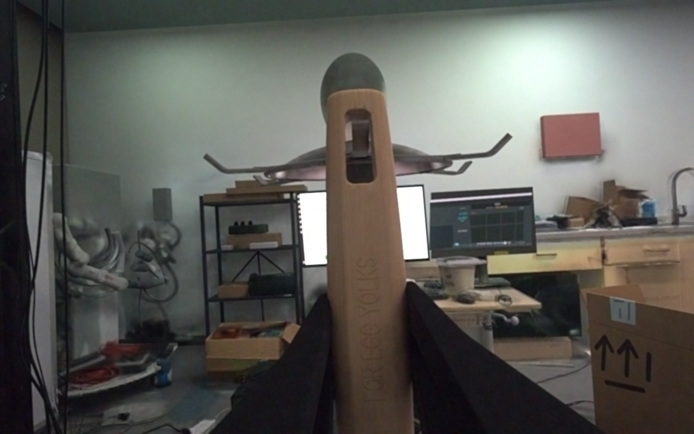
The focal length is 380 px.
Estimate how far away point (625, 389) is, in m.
1.42
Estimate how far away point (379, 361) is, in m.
0.10
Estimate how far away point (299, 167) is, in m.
0.14
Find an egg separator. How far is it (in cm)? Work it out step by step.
Position in the image: (381, 300)
Edges: (326, 264), (404, 260)
Size in pixels = √((404 - 326)² + (264 - 260)²) = 78 px
Physical size ≈ 2.2 cm
Distance from the camera = focal length × physical size / size in pixels = 380 × 2.2 / 78 = 10.7 cm
